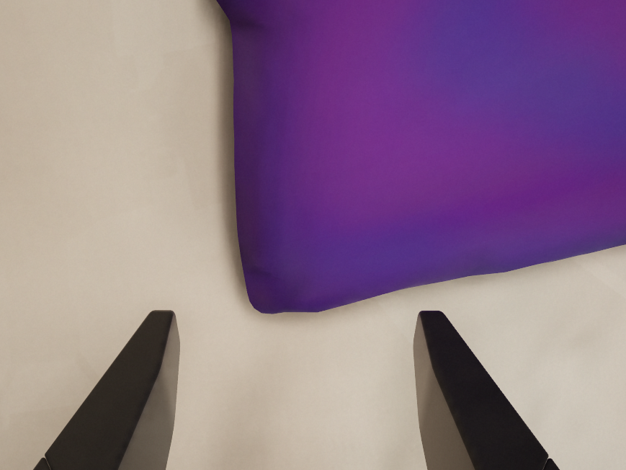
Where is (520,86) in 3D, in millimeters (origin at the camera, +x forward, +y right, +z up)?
(154, 44, 31)

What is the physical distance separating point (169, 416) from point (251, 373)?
0.216 feet

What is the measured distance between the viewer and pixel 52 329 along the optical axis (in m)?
0.161

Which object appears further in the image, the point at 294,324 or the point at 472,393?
the point at 294,324

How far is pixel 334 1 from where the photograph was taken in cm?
13.4

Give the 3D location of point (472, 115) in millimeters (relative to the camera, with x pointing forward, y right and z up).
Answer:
(153, 34, 25)

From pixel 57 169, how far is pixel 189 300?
0.145ft

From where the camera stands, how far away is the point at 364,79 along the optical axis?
14.2cm

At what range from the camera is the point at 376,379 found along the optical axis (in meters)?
0.202

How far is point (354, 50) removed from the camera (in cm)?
13.9

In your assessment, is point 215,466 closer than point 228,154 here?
No

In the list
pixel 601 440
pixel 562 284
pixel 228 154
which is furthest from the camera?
pixel 601 440

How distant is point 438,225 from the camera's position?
6.52 inches

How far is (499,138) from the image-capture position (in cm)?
15.8

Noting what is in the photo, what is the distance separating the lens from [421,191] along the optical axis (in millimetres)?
158

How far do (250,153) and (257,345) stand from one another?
5.8 cm

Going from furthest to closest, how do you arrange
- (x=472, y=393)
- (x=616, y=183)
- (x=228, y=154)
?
(x=616, y=183) > (x=228, y=154) > (x=472, y=393)

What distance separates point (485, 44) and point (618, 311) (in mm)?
116

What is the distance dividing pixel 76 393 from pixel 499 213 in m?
0.109

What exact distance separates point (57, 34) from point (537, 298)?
146 mm

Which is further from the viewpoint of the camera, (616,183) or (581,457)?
(581,457)

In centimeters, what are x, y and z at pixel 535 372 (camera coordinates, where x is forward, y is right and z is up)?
(22.4, 6.9, -4.2)

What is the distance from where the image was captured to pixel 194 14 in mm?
141
